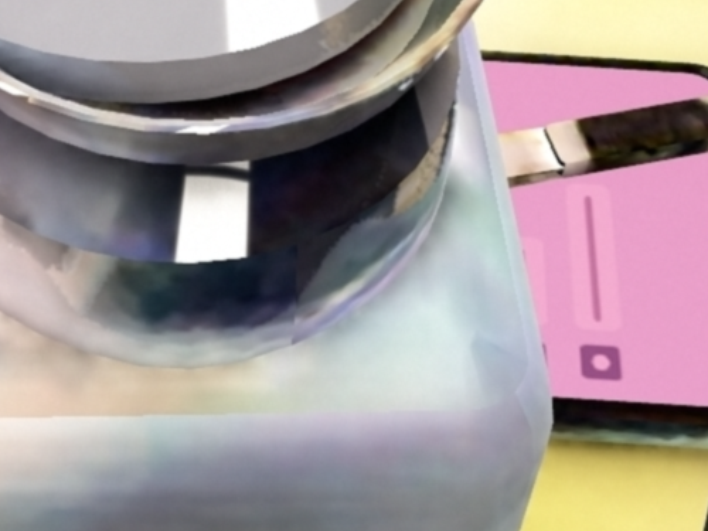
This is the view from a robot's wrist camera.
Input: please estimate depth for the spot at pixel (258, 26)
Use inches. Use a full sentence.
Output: Relative to the camera, the spot at pixel (258, 26) sits at a depth of 3.6 inches.
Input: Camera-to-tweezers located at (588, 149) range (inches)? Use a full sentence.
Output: From the look of it, the tweezers located at (588, 149) are 9.6 inches from the camera.
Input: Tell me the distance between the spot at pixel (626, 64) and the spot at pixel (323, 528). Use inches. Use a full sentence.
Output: The vector from the spot at pixel (626, 64) to the spot at pixel (323, 528) has a length of 6.6 inches.
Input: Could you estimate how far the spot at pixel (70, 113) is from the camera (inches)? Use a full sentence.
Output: The distance from the camera to the spot at pixel (70, 113) is 3.4 inches.
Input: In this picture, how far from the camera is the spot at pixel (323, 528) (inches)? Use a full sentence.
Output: Seen from the camera, the spot at pixel (323, 528) lies at a depth of 4.5 inches.
